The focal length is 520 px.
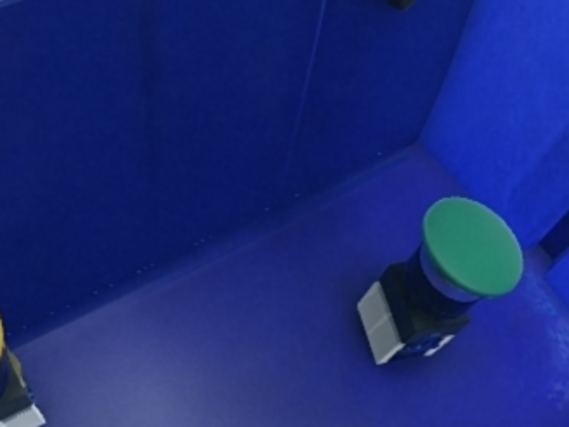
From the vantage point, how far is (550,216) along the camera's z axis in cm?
26.6

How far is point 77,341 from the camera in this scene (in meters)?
0.201

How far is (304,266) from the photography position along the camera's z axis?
0.249 meters

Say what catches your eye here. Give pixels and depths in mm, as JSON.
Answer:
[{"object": "green button", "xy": [450, 264], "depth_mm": 172}]

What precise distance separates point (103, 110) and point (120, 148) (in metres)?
0.019

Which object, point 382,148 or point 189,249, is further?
point 382,148

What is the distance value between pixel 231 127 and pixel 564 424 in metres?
0.219

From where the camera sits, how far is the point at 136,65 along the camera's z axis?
0.142 meters

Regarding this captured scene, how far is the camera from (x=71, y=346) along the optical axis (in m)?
0.199

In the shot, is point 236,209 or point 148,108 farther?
point 236,209

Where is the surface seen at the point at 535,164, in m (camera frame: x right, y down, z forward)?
(0.137, -0.028, 0.263)

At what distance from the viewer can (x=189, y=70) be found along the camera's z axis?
154mm

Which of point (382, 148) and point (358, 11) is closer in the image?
point (358, 11)

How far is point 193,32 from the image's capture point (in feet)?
0.474

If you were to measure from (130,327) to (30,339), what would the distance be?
0.143 feet

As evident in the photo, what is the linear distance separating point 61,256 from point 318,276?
12.0 centimetres

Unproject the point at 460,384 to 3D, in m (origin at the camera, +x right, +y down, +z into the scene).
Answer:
(0.086, 0.077, 0.232)

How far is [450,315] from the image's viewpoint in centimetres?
19.3
